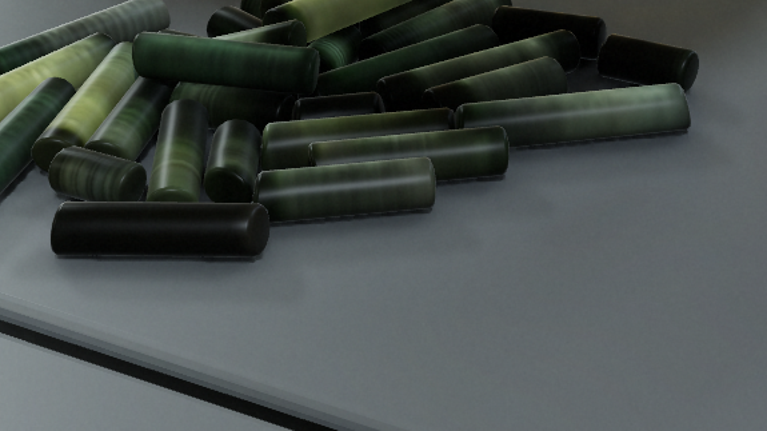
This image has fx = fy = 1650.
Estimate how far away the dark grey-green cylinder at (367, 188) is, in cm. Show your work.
Real span: about 2.8 cm
Edge pixels: (253, 198), (436, 182)
Apparent span = sqrt((436 - 253)^2 + (198 - 182)^2) = 184 px
Depth = focal length * real span / apparent span = 1650 * 2.8 / 184 = 25.1 cm
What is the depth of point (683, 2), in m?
0.338
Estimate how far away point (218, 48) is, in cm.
28.4
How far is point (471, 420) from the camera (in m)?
0.211
